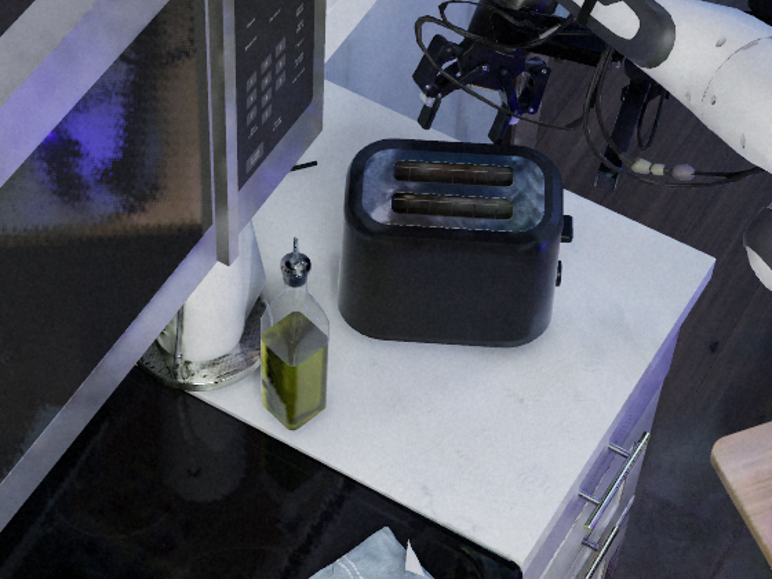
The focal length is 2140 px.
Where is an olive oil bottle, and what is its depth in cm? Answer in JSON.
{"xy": [302, 364], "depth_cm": 227.1}
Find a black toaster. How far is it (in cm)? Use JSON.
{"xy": [433, 257], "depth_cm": 230.8}
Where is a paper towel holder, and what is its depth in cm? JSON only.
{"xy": [200, 375], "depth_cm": 239.5}
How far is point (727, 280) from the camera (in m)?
3.630
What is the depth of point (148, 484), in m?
2.327
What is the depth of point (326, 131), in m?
2.631
